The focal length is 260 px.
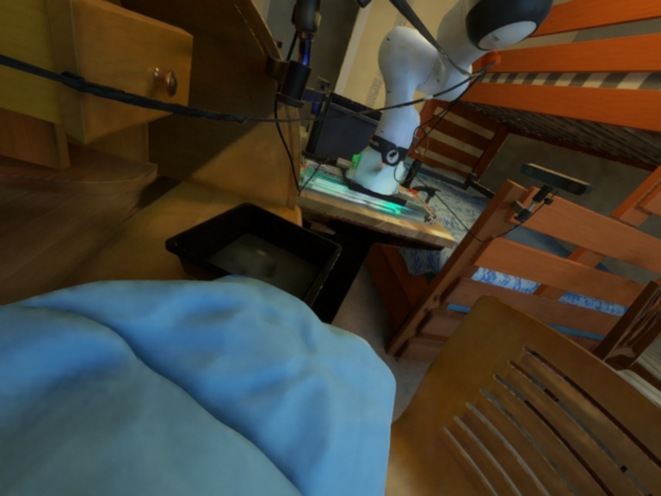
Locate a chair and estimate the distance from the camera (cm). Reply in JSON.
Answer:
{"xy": [466, 352], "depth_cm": 50.7}

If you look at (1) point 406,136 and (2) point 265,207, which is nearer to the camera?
(2) point 265,207

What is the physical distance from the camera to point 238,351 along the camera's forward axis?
13.6 cm

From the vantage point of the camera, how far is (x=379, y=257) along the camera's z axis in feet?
5.98

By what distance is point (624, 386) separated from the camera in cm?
36.1

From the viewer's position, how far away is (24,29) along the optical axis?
0.15 meters

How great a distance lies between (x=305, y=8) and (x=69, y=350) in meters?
0.31

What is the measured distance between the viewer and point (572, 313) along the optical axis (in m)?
1.28

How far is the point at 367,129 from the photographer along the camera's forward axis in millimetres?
1030

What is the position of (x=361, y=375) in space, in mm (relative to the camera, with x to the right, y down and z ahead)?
(19, 77, 157)

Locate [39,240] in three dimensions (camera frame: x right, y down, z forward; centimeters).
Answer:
(-32.0, -0.8, 28.5)

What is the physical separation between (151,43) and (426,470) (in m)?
0.78

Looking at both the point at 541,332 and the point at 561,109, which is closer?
the point at 541,332

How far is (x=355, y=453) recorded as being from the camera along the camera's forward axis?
0.13 metres

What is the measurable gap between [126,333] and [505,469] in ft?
2.01

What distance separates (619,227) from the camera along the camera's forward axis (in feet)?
3.27

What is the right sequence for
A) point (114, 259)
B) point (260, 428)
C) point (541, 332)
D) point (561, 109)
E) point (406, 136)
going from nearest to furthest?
point (260, 428) → point (114, 259) → point (541, 332) → point (406, 136) → point (561, 109)

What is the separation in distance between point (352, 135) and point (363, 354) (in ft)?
3.34
